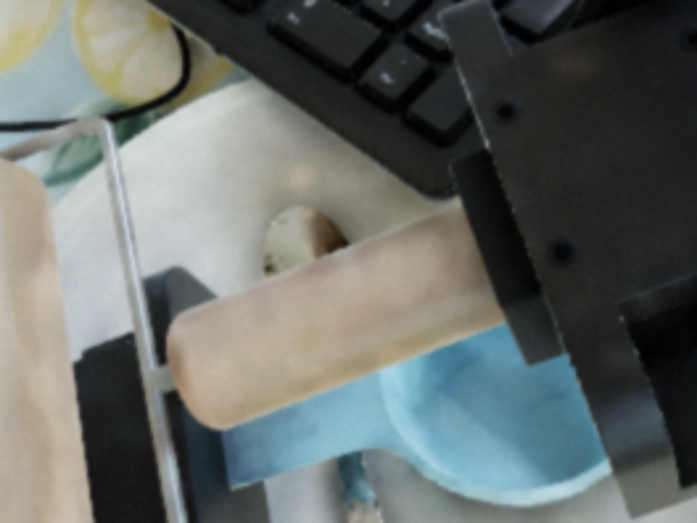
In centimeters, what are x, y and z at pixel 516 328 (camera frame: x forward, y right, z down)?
(20.3, 3.0, 1.2)

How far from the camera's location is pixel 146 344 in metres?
0.225

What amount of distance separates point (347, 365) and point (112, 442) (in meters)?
0.089

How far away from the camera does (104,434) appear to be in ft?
0.911

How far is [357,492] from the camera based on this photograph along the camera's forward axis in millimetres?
304

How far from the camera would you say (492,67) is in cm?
20.6

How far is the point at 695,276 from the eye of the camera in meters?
0.178

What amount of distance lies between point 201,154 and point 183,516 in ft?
0.539

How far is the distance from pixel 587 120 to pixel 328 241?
0.149 metres

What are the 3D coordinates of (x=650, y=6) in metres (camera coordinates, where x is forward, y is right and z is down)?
(0.202, 0.054, -0.045)

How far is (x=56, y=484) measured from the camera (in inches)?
8.41

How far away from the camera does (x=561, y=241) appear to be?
0.187m

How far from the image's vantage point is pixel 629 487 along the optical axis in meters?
0.187

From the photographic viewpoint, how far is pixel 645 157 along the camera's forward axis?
189 millimetres

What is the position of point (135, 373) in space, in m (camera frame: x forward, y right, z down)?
(0.282, -0.052, 0.028)
